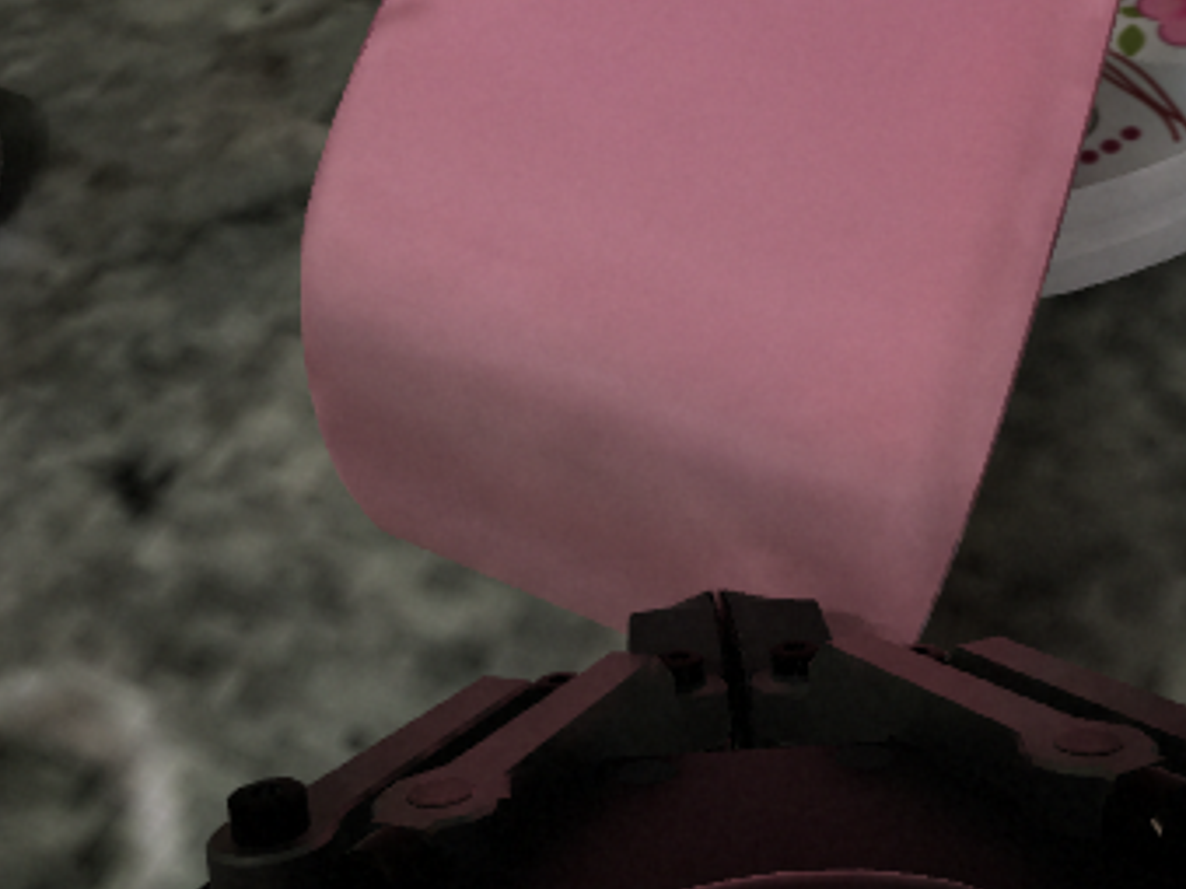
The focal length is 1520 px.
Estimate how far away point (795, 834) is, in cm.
12.3
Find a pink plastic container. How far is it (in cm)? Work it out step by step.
Position in the image: (809, 274)
Endpoints: (367, 33), (1062, 222)
Span in pixels = √((1062 - 367)² + (222 - 33)²) = 720 px
True span ≈ 9.8 cm
Distance = focal length × true span / span in pixels = 1520 × 9.8 / 720 = 20.7 cm
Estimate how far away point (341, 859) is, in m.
0.113
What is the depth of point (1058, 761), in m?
0.118
